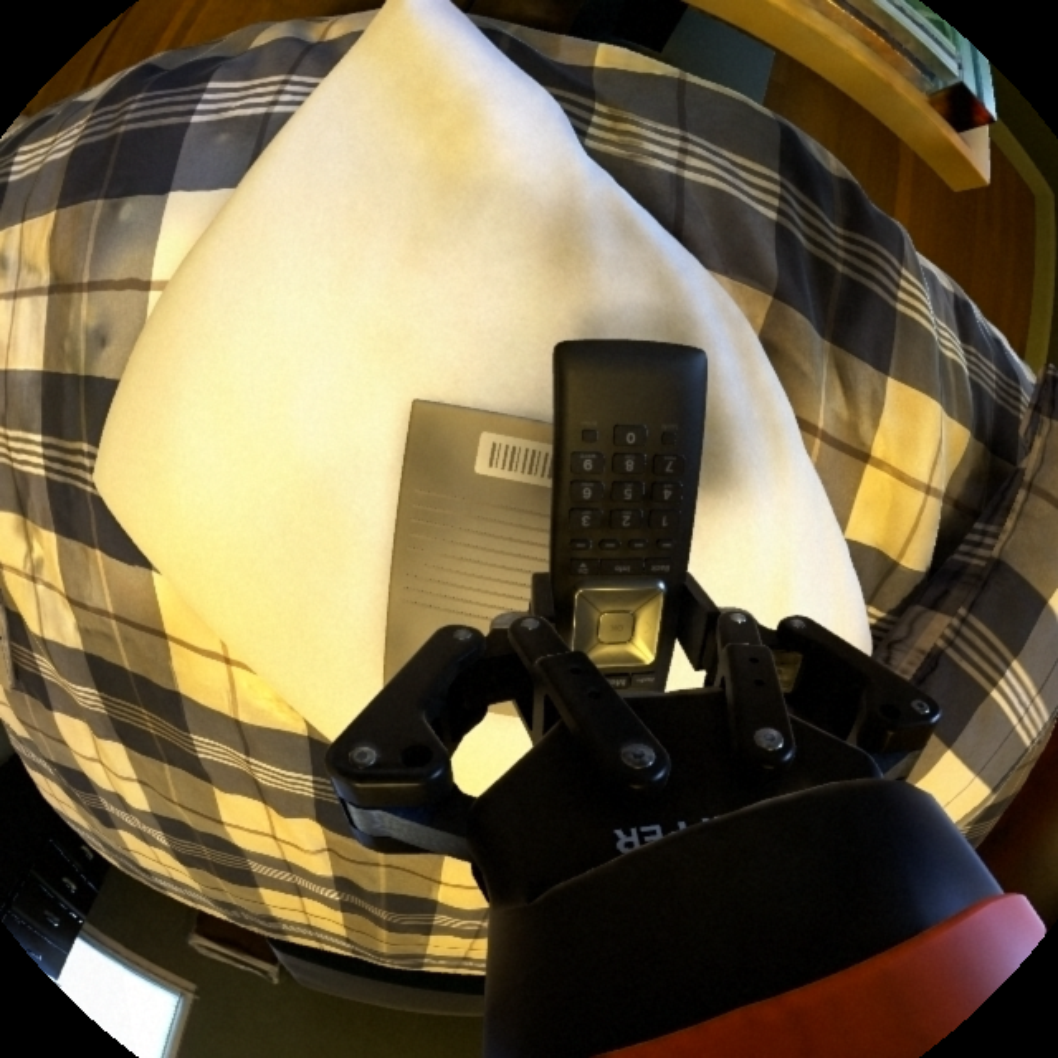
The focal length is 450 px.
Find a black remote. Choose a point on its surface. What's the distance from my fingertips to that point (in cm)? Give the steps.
Where the fingertips would meet: at (609, 592), depth ≈ 17.0 cm
Black remote: at (612, 607), depth ≈ 15.3 cm
Forward = object depth - fingertip depth = 15.3 - 17.0 = -1.7 cm
Right of the fingertips ≈ -0.2 cm
Down from the fingertips ≈ 0.3 cm
Distance = √(forward² + right² + down²) = √((-1.7)² + (-0.2)² + 0.3²) = 1.7 cm
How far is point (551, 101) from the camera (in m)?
0.178
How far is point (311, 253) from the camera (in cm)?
18.8
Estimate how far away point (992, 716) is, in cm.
21.9
